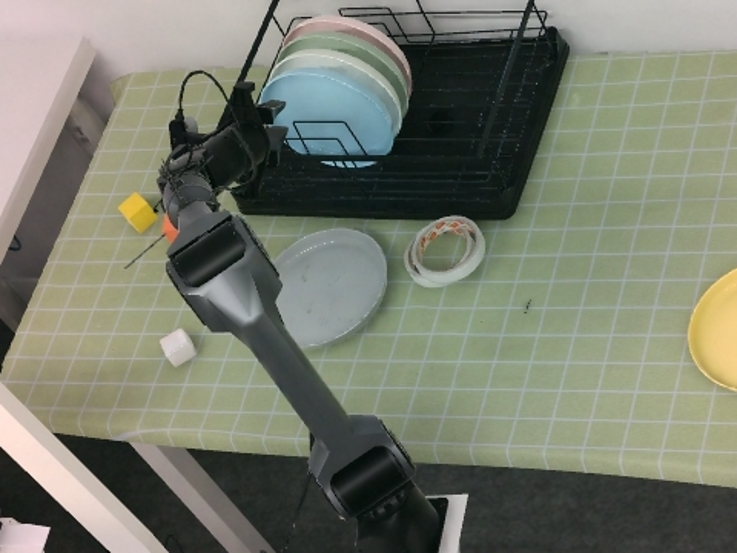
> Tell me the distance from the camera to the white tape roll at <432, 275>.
2.65 m
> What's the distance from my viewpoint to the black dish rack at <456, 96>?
2.85 m
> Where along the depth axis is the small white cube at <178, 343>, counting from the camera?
2.76 m
